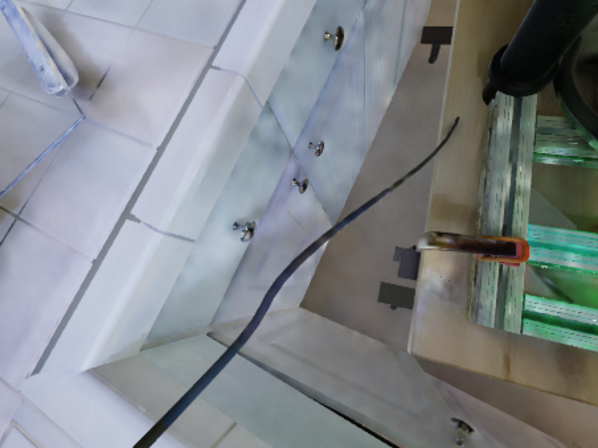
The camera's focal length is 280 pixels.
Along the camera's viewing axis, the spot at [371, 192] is 113.0 cm out.
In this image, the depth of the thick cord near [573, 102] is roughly 26.8 cm.
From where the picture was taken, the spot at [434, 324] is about 31.0 cm away.
